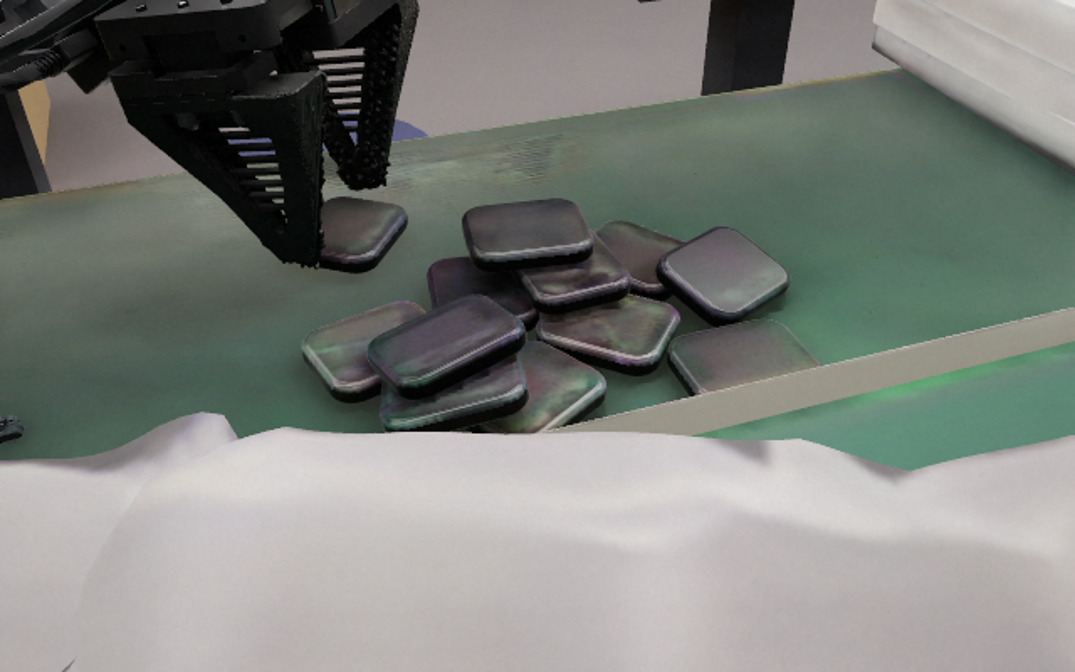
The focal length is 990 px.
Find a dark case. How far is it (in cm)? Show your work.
Position in the image: (553, 241)
Edges: (465, 241), (589, 229)
Size in the image = √((589 − 465)² + (241 − 229)²) = 125 px
True size ≈ 4.5 cm
Depth = focal length × true size / size in the image = 990 × 4.5 / 125 = 35.6 cm
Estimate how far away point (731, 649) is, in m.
0.160
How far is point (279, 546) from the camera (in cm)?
16.2
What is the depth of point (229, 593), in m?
0.155
